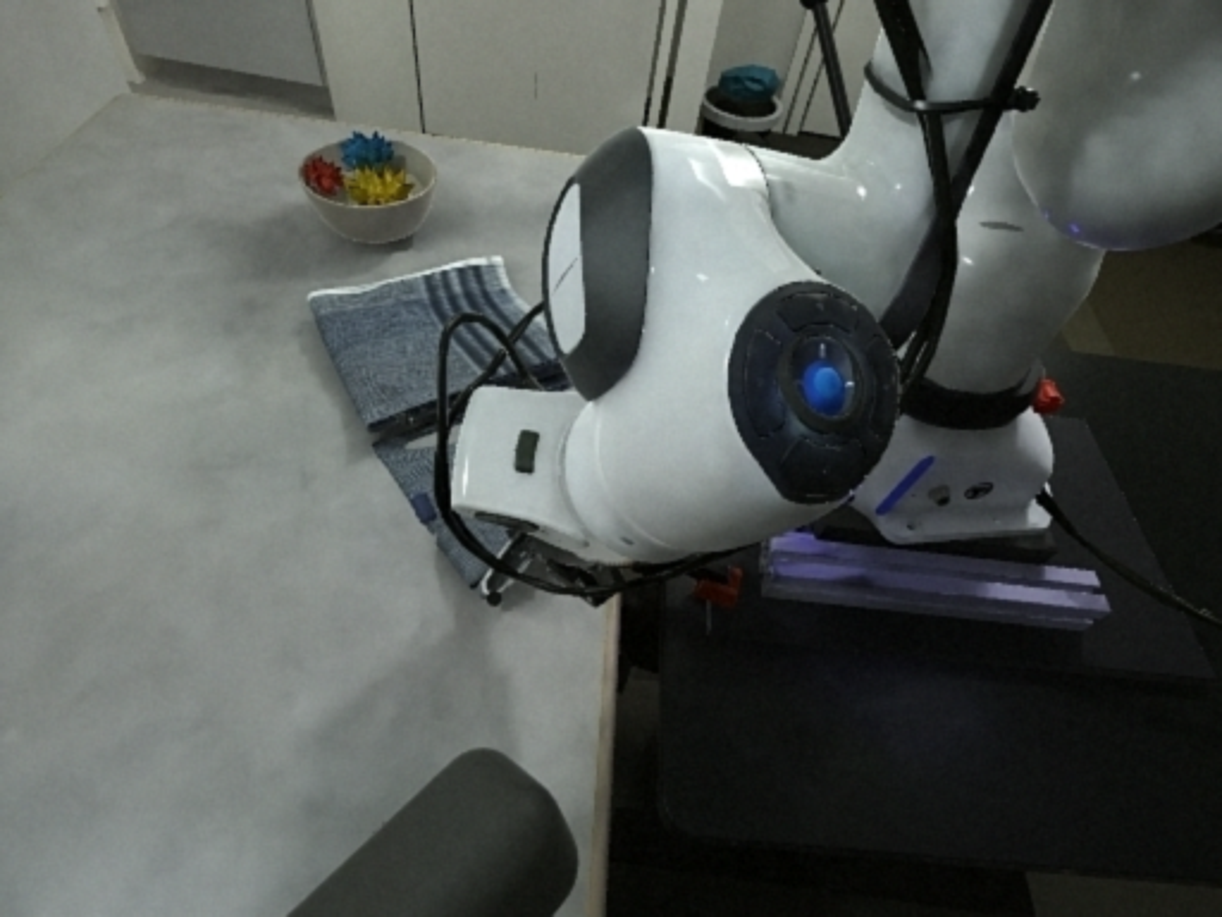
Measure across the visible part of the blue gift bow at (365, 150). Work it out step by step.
Physical size ~ 5.5 cm
Endpoints: (341, 150), (390, 150)
Size in the image = 390 - 341 = 49 px
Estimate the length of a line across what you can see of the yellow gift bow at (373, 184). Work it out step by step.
Physical size ~ 6.2 cm
Endpoints: (348, 188), (405, 181)
Size in the image = sqrt((405 - 348)**2 + (188 - 181)**2) = 57 px
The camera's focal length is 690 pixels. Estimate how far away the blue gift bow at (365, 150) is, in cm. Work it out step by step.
Depth = focal length * physical size / size in the image = 690 * 5.5 / 49 = 77.4 cm
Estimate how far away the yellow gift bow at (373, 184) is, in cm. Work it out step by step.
Depth = focal length * physical size / size in the image = 690 * 6.2 / 57 = 75.1 cm
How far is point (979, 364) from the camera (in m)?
0.47
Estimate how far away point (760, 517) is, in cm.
22.9
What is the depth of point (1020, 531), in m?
0.58
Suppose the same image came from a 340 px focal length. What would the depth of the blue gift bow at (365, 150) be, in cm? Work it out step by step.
Depth = focal length * physical size / size in the image = 340 * 5.5 / 49 = 38.2 cm
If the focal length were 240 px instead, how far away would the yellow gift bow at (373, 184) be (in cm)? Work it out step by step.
Depth = focal length * physical size / size in the image = 240 * 6.2 / 57 = 26.1 cm
